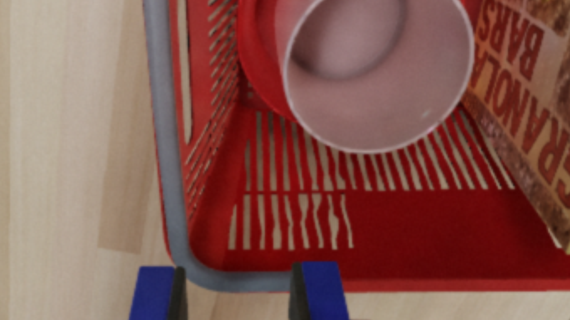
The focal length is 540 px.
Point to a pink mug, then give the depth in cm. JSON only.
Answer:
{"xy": [357, 74], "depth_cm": 33.8}

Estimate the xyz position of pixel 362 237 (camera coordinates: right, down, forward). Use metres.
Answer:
(0.039, 0.039, 0.274)

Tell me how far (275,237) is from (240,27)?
0.582 feet

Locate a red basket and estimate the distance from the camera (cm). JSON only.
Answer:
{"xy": [408, 228], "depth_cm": 28.0}

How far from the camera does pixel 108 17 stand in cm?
32.3

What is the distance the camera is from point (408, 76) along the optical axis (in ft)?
0.979

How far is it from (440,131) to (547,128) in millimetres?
100

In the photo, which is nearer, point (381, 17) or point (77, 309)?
point (381, 17)

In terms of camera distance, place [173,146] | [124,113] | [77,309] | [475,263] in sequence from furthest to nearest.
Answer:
[77,309]
[124,113]
[475,263]
[173,146]

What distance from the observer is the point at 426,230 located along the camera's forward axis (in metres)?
0.280

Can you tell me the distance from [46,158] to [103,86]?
2.74 inches

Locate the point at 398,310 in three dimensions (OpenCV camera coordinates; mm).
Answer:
(93, 125, 450)

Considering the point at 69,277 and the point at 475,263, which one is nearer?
the point at 475,263

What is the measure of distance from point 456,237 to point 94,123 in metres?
0.234

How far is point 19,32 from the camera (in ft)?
1.058

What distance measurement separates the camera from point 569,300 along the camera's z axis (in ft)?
1.501

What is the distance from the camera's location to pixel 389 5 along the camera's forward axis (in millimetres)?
324

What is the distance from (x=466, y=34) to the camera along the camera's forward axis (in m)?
0.236

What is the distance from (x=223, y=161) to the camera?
12.05 inches
